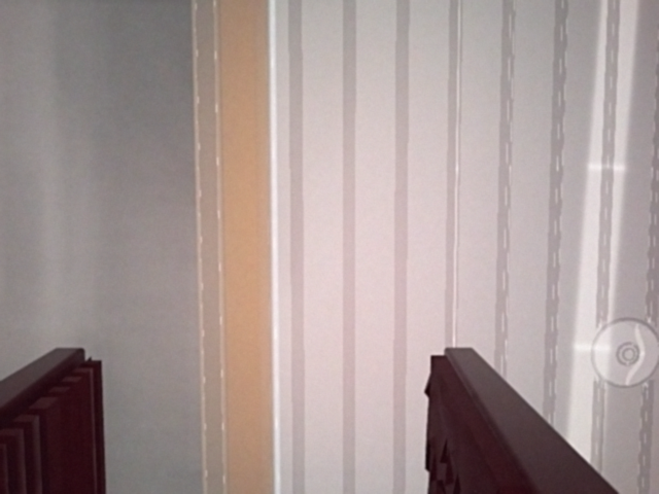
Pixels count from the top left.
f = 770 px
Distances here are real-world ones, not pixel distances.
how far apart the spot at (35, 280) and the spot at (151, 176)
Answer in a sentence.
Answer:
The 3D distance between the spot at (35, 280) and the spot at (151, 176) comes to 31 millimeters.
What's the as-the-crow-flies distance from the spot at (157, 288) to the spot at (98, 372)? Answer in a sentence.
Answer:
In the real scene, the spot at (157, 288) and the spot at (98, 372) are separated by 54 millimeters, point to point.
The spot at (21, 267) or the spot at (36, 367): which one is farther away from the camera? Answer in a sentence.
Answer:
Looking at the spot at (21, 267) and the spot at (36, 367), the one further back is the spot at (21, 267).
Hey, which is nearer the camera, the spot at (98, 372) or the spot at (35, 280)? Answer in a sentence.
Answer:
In the comparison between the spot at (98, 372) and the spot at (35, 280), the closer to the camera is the spot at (98, 372).
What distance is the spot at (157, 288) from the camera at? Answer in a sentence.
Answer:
The distance between the camera and the spot at (157, 288) comes out to 153 millimeters.
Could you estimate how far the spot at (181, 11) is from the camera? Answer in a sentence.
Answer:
From where the picture was taken, the spot at (181, 11) is about 147 millimeters away.
